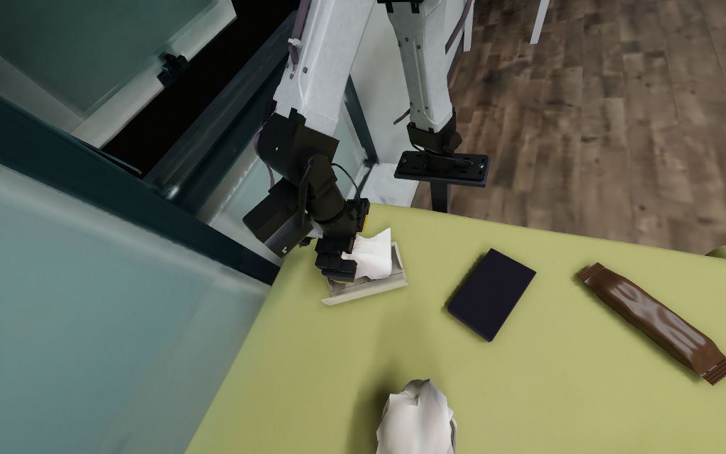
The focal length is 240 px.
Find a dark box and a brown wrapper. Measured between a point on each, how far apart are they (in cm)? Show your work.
Dark box: pixel (510, 276), depth ≈ 40.7 cm
Brown wrapper: pixel (661, 333), depth ≈ 31.8 cm
Gap across the image ≈ 15.7 cm
Depth gap = 40.7 - 31.8 = 8.9 cm
Straight-line distance = sqrt(gap across the image^2 + depth gap^2) = sqrt(15.7^2 + 8.9^2) = 18.0 cm
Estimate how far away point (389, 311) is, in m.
0.462
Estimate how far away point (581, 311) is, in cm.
37.8
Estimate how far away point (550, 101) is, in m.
1.521
